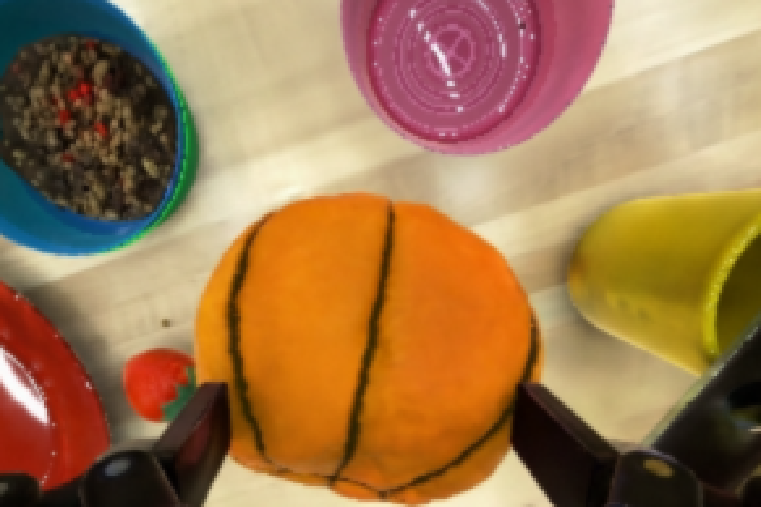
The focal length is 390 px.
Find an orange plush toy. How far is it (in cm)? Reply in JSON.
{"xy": [383, 388], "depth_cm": 10.6}
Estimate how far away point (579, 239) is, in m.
0.233
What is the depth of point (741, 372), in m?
0.138
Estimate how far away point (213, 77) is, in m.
0.222
